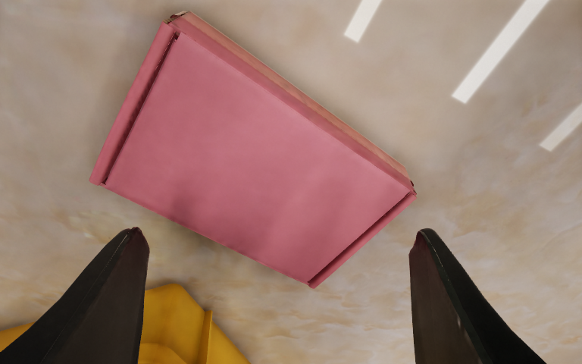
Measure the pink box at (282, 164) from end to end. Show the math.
True span ≈ 13.0 cm
Endpoints: (128, 91), (394, 218)
Span in the image = √((394 − 128)² + (218 − 91)²) = 295 px
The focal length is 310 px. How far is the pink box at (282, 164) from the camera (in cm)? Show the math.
Distance from the camera = focal length × true span / span in the image = 310 × 13.0 / 295 = 13.7 cm
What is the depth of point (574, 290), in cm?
23.0
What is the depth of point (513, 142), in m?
0.162
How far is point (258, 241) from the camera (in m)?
0.162
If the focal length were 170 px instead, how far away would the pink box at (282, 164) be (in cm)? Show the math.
Distance from the camera = focal length × true span / span in the image = 170 × 13.0 / 295 = 7.5 cm
